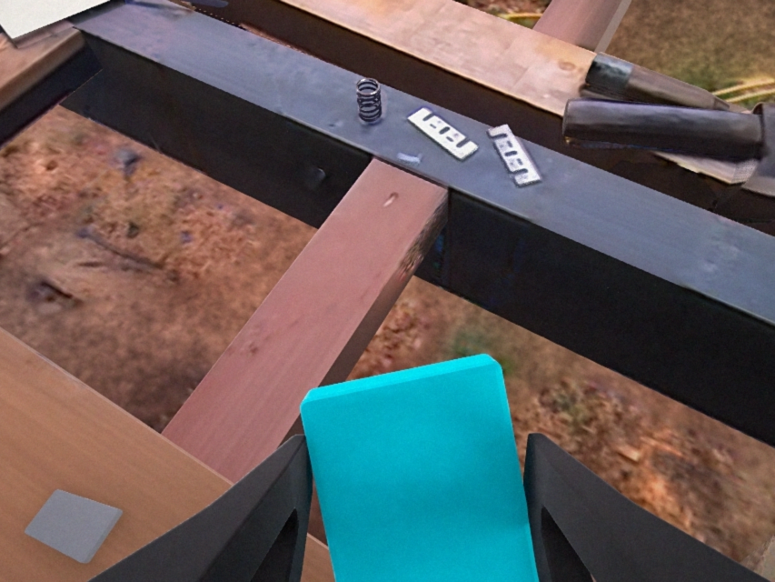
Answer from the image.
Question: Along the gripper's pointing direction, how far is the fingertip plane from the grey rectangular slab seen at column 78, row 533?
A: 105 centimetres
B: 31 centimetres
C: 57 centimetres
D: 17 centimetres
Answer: D

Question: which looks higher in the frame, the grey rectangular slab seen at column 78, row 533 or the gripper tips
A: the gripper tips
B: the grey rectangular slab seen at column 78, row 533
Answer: A

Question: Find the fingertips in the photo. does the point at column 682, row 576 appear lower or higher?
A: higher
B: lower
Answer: B

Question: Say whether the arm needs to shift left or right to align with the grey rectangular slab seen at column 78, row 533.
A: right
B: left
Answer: B

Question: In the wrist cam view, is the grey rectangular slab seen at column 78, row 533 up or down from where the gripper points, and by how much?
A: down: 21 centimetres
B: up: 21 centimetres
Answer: A

